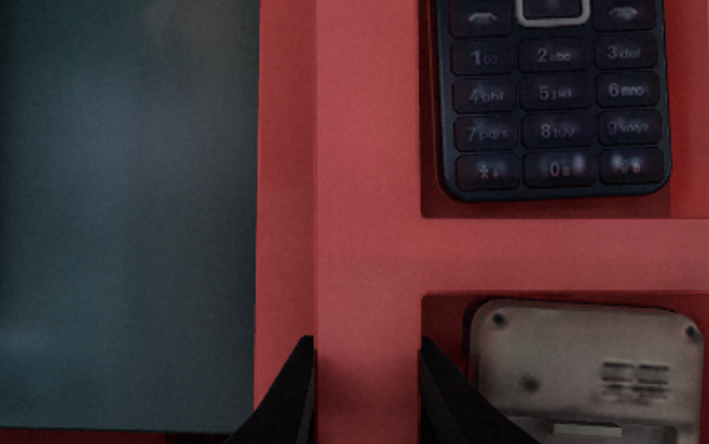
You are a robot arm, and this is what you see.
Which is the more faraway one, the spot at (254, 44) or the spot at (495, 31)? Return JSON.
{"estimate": "spot at (254, 44)"}
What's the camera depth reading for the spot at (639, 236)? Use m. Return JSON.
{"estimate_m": 0.116}
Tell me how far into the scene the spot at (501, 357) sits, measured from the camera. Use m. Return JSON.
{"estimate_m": 0.117}
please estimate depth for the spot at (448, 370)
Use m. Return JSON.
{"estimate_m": 0.103}
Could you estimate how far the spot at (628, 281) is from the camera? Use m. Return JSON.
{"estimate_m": 0.116}
